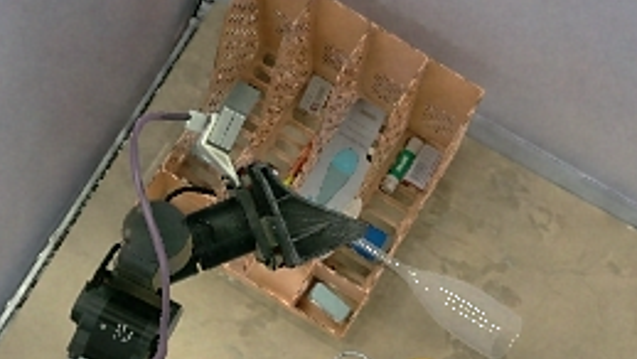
Can you tell how far the light brown file organizer located at [399, 65] is from the camera in m? Answer: 1.53 meters.
how far away is the clear wine glass located at [478, 333] from the camera in this shot
Report lengths in m. Answer: 1.15 meters.
The surface at [13, 333] is less than 0.8 meters from camera, true? Reply YES or NO. Answer: NO.
How distant is the clear wine glass located at [478, 333] from the light brown file organizer located at [399, 65] in m? Answer: 0.49 meters.
What distance is there between the surface at [136, 30] and the surface at [57, 357] in m? Answer: 0.45 meters.
What's the distance to the surface at [434, 8] from the camera position in m? Answer: 1.50 meters.
